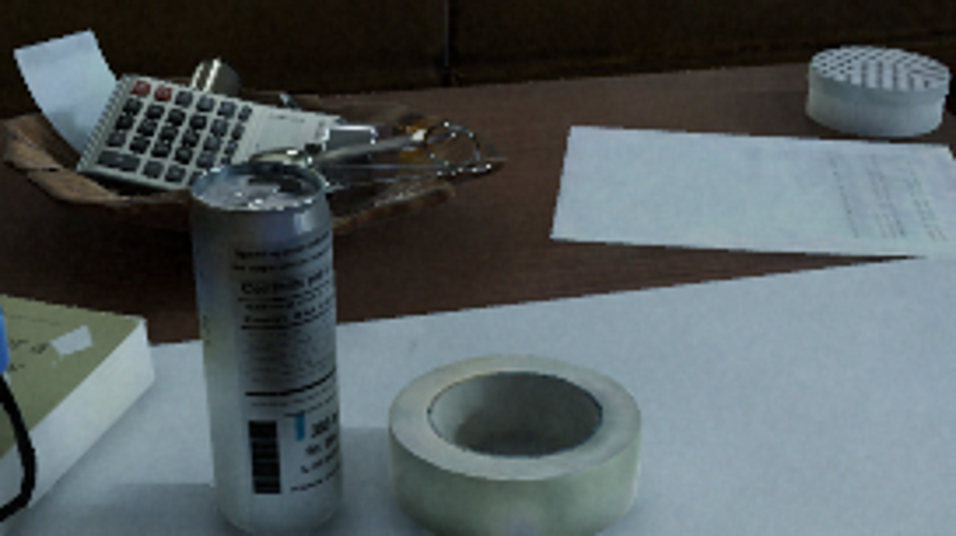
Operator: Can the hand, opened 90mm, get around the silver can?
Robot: Yes.
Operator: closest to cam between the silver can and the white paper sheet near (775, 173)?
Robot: The silver can.
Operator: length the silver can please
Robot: 161mm.
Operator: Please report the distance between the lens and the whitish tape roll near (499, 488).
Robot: 673mm.
